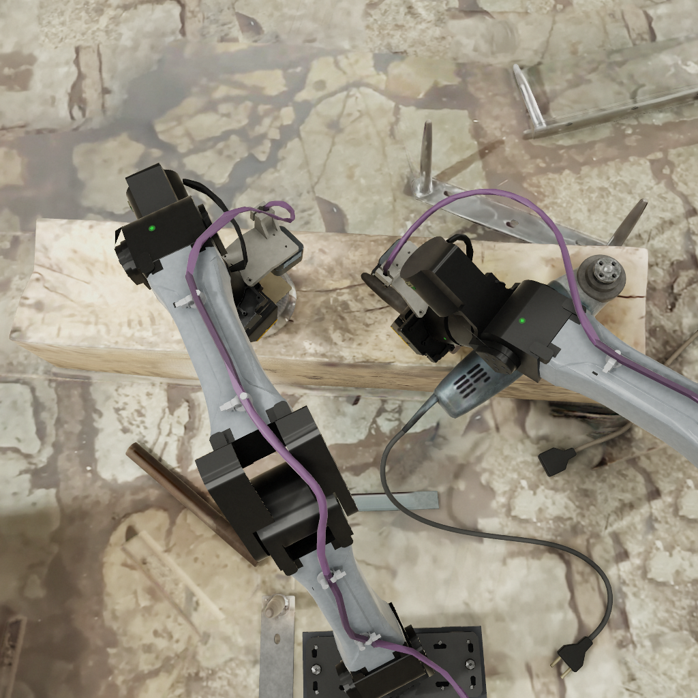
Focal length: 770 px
- the power cord at (573, 659) distance to camera (centimetres): 98.0
- depth order the teal angle grinder at (479, 383) vs the power cable at (553, 463) - farther: power cable
- larger camera distance the surface at (602, 11) or the metal bracket at (272, 619): surface at (602, 11)
- Distance (the power cable at (553, 463), the metal bracket at (272, 619)) (centimetres): 43.5
